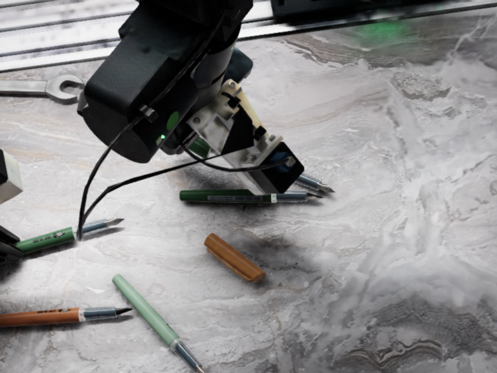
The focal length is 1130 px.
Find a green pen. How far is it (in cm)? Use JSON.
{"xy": [168, 337], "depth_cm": 89.8}
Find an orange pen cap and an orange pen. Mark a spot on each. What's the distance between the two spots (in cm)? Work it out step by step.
Orange pen cap: pixel (228, 258), depth ≈ 92.9 cm
Orange pen: pixel (60, 315), depth ≈ 91.5 cm
Gap across the image ≈ 14.3 cm
Depth gap = 92.9 - 91.5 = 1.4 cm
Distance = √(gap across the image² + depth gap²) = √(14.3² + 1.4²) = 14.4 cm
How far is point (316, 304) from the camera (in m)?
0.914
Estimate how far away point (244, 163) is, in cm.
87.0
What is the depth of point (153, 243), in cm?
95.5
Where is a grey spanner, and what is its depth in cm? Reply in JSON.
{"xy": [54, 87], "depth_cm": 103.9}
